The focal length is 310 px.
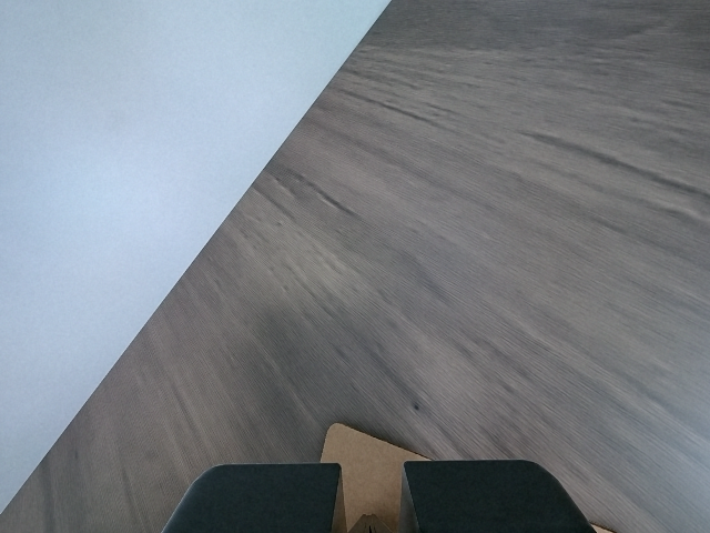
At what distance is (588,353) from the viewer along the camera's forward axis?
11.8 cm

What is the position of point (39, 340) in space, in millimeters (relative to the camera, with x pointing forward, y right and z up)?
(214, -222, -52)

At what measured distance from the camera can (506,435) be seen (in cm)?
12.1

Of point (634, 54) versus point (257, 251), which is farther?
point (257, 251)

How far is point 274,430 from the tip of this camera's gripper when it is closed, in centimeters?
6.8

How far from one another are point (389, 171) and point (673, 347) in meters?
0.151

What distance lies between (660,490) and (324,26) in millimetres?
312

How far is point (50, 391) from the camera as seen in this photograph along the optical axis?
0.781 ft

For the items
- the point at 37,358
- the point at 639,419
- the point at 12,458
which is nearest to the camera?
the point at 639,419

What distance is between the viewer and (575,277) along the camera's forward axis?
5.03 inches

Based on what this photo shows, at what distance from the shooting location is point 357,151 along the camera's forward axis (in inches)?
8.21

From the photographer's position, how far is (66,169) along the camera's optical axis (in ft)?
0.582

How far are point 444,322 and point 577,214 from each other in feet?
0.247

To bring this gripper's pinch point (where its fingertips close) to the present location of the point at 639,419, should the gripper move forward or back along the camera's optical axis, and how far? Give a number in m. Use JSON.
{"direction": "back", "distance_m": 0.020}

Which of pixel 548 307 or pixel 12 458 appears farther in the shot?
pixel 12 458

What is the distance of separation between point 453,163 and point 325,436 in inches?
6.33

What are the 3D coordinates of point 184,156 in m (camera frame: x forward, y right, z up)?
(0.215, -0.120, 0.078)

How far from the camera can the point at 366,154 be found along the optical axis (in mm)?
204

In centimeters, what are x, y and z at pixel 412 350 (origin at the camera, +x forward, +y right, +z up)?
(14.9, 2.8, -4.1)

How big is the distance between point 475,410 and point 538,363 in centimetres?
3.2

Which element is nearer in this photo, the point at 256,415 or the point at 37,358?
the point at 256,415

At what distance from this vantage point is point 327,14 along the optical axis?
22.9 centimetres

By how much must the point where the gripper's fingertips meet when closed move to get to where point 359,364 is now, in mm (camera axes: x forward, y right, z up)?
(32, -3, 56)

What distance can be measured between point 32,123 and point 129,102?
0.152ft

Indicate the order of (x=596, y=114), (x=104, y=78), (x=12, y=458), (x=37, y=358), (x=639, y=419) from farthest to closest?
(x=12, y=458) → (x=37, y=358) → (x=104, y=78) → (x=596, y=114) → (x=639, y=419)

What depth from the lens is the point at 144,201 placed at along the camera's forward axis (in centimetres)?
21.3

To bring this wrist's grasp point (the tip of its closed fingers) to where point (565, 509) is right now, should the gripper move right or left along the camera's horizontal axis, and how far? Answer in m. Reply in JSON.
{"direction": "right", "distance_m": 0.018}
